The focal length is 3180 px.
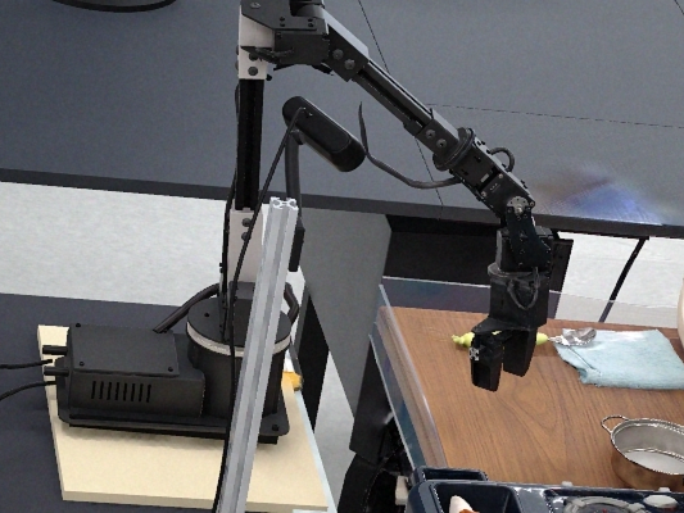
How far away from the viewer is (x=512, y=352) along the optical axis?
2893 mm

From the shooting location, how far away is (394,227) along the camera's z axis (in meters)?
3.40

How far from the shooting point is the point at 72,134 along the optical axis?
10.751 feet

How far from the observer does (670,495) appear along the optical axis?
281.0 cm

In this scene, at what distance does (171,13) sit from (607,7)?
579 mm

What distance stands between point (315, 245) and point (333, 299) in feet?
0.42

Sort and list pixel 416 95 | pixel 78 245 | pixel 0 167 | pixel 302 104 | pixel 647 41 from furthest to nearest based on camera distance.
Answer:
1. pixel 78 245
2. pixel 647 41
3. pixel 416 95
4. pixel 0 167
5. pixel 302 104

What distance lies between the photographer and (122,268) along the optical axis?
465.7 cm

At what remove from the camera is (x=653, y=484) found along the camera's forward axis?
9.469 ft

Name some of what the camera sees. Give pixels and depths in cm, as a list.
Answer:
- green-handled spoon (585, 335): 313.7 cm
- light blue cloth (637, 357): 312.8 cm
- silver pot (674, 450): 296.7 cm

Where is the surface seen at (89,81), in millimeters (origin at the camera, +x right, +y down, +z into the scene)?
(-271, -188, 3406)

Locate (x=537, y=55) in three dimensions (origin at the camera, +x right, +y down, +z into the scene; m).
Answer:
(0.227, -0.233, 3.691)

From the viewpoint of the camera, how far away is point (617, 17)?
151.53 inches

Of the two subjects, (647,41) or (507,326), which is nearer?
(507,326)

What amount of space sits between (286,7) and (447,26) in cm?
102.1

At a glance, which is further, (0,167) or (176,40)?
(176,40)

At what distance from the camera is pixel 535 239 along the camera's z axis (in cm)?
281.5

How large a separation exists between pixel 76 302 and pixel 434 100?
61.7 cm
